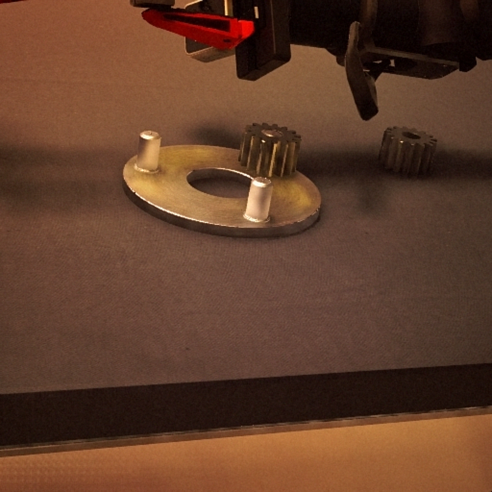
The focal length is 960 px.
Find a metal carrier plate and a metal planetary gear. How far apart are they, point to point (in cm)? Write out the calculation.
Metal carrier plate: at (156, 164), depth ≈ 65.7 cm
Metal planetary gear: at (414, 157), depth ≈ 74.9 cm
Difference across the image ≈ 19.3 cm
Depth difference = 74.9 − 65.7 = 9.2 cm
Distance = √(difference across the image² + depth difference²) = √(19.3² + 9.2²) = 21.4 cm
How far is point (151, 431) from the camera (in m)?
0.463
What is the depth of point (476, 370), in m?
0.516
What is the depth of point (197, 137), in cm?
75.4
